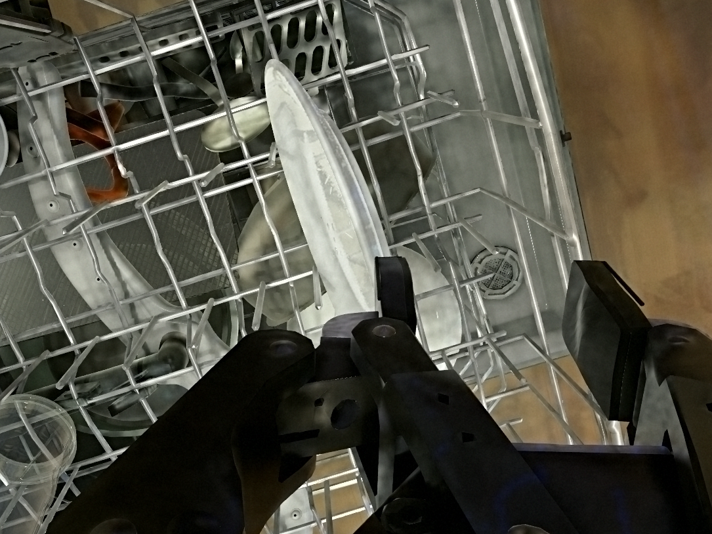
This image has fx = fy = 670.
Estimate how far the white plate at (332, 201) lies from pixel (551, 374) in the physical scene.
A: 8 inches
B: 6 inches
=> A
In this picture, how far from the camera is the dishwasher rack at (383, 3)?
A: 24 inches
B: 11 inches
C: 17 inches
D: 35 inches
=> A
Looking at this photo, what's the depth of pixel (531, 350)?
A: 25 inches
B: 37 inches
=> B
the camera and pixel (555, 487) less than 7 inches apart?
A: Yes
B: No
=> A
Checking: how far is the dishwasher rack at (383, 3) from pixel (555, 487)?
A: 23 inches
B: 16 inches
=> A
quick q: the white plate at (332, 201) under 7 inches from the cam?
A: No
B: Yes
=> A
